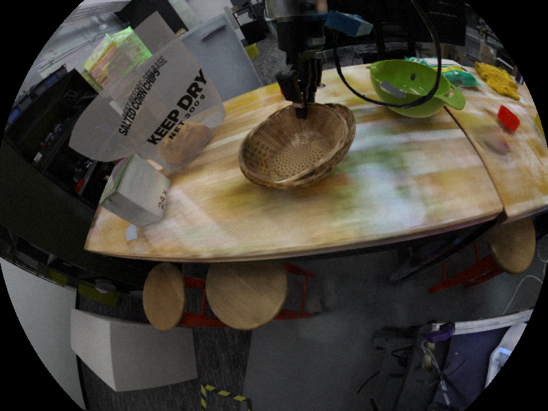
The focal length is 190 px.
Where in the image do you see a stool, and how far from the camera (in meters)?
(158, 302), 0.719 meters

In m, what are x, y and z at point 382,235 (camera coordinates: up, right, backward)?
(-0.044, 0.161, -0.252)

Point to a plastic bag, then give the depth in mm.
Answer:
(158, 98), 349 mm

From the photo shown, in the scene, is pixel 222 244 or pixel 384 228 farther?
pixel 222 244

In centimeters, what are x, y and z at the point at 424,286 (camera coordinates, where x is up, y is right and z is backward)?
(-49.6, 91.9, -85.5)

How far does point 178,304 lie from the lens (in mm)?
680

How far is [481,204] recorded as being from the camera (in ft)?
0.631

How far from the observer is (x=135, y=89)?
0.299 m

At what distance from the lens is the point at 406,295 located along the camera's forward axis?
0.883 metres

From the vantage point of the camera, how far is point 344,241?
0.271 m

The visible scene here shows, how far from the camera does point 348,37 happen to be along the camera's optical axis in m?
0.914

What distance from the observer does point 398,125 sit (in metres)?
0.328

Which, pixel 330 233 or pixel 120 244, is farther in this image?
pixel 120 244

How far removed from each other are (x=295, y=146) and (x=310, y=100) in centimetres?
9.6

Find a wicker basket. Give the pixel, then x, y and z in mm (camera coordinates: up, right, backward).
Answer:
(282, 139), at (137, 18, -383)

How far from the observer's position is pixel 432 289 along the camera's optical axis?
0.787m

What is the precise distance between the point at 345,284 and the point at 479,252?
40.14 inches

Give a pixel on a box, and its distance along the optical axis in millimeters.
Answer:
(145, 191), 419 millimeters

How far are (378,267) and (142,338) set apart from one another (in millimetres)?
1574

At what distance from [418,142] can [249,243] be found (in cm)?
38.3

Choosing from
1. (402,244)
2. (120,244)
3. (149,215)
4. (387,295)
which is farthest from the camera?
(387,295)
